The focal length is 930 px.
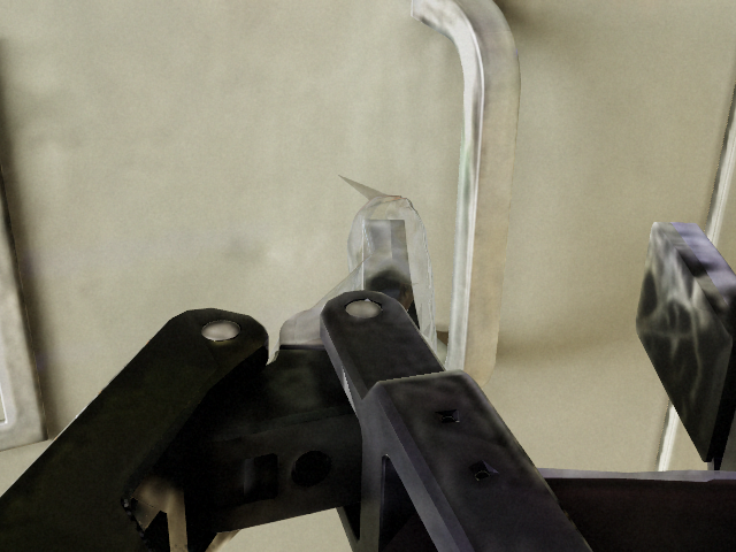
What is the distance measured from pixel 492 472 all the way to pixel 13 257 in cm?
12.4

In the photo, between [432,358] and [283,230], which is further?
[283,230]

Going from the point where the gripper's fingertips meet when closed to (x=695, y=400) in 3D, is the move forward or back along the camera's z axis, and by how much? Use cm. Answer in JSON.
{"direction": "back", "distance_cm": 3.2}

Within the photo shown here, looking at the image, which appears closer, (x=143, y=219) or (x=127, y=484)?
(x=127, y=484)

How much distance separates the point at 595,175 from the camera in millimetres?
239

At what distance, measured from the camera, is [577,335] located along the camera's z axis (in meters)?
0.262

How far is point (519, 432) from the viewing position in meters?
0.269

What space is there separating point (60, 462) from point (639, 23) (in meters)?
0.179

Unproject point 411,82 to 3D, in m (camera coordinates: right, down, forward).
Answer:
(0.009, -0.042, 0.204)

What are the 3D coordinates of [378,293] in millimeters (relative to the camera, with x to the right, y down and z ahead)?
(1, 2, 127)

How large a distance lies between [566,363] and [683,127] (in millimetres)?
72

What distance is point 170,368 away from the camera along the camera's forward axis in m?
0.111

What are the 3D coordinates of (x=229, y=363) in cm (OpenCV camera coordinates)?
(-1.7, 1.1, 11.2)

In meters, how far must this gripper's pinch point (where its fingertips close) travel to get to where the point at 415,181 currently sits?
0.050

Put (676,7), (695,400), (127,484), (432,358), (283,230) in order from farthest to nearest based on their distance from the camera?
1. (676,7)
2. (283,230)
3. (695,400)
4. (432,358)
5. (127,484)

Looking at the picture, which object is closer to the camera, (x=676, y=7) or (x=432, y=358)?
(x=432, y=358)

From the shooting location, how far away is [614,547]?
90mm

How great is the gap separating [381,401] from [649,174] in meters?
0.169

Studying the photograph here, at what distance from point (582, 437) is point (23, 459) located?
0.161 meters

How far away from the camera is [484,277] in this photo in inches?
7.70

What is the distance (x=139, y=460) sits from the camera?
0.315 feet

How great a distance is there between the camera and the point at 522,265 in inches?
9.51

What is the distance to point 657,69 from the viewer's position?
232 millimetres

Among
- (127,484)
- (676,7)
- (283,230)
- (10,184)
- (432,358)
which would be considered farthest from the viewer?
(676,7)

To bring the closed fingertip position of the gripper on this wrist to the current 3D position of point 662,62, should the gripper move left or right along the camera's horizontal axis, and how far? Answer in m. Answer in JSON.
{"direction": "right", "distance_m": 0.046}

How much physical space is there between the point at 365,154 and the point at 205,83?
0.040 meters

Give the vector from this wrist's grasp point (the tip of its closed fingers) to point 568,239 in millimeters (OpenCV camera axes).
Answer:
(25, -5, 73)
